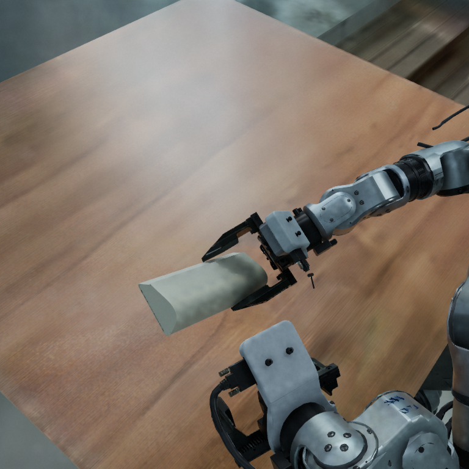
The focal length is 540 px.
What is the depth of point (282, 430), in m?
0.45
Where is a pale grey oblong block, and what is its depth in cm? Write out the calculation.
Pixel: (236, 271)
Opposite edges: (195, 265), (217, 313)
Span in the image = √((217 − 195)² + (313 − 265)²) = 53 px
Actual span ≈ 6.6 cm
Depth = focal length × actual span ÷ span in the image = 540 × 6.6 ÷ 53 = 67.2 cm
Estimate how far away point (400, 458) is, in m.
0.39
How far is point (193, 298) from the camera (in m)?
0.60
